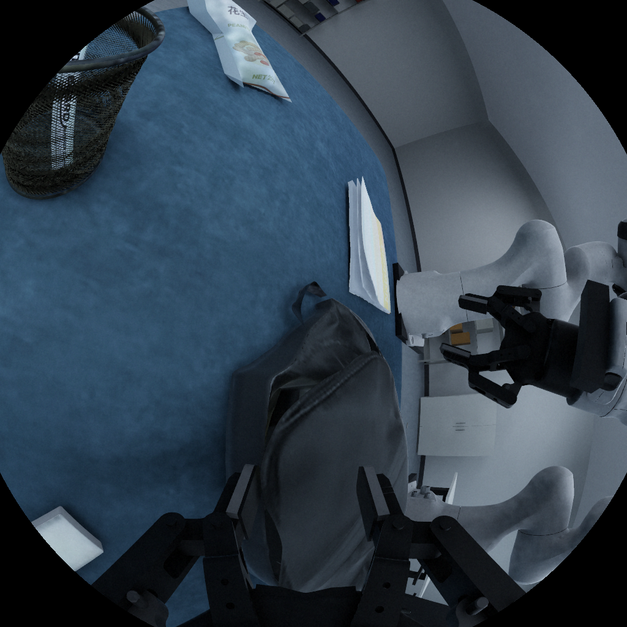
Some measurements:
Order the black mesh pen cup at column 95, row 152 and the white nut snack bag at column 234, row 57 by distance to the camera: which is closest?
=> The black mesh pen cup
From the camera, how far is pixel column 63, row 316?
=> About 8.3 cm
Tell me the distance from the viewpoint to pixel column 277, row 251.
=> About 23.3 cm
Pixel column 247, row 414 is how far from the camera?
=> About 15.0 cm
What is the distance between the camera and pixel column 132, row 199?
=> About 12.1 cm
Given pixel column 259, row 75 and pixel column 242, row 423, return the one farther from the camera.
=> Pixel column 259, row 75
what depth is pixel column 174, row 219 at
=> About 14.8 cm
